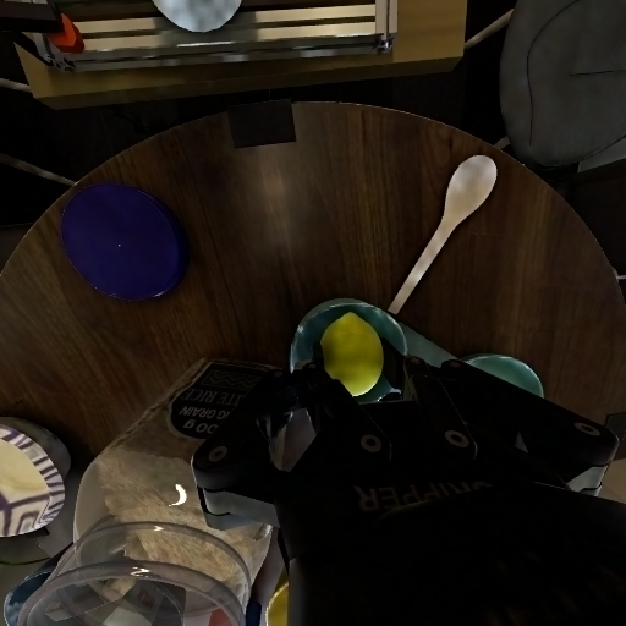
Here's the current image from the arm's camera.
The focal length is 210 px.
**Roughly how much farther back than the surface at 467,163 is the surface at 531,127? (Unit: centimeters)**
55.9 cm.

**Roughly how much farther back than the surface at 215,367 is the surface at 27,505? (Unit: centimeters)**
4.4 cm.

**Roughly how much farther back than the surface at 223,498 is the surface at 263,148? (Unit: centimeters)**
10.9 cm.

